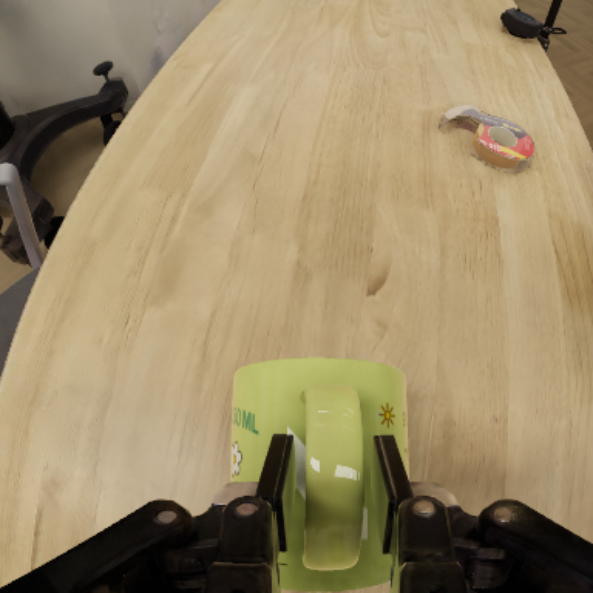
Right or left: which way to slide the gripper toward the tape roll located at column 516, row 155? Right
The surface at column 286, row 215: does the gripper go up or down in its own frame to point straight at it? Up
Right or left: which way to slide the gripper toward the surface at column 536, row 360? Right
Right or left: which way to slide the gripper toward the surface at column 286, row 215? Left
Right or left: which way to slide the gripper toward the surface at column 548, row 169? Right
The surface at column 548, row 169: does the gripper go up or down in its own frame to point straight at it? Up
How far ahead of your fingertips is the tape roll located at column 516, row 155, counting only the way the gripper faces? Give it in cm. 20.3 centimeters
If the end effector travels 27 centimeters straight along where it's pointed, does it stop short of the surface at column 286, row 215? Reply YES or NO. NO
